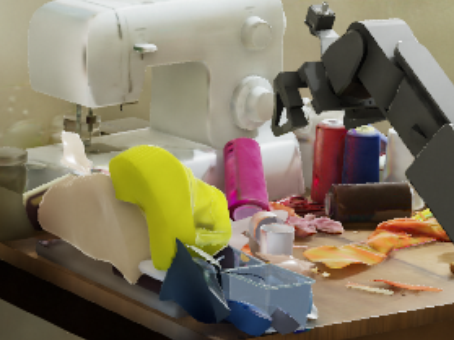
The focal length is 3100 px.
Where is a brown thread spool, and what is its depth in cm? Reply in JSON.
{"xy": [391, 194], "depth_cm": 407.0}
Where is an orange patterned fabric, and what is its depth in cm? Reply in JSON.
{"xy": [392, 230], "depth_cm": 400.7}
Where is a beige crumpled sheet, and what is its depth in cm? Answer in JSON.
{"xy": [106, 231], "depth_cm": 368.2}
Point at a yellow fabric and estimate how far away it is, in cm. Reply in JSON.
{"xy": [197, 217], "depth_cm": 363.7}
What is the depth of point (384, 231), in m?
3.998
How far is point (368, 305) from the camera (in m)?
3.722
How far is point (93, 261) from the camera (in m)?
3.754
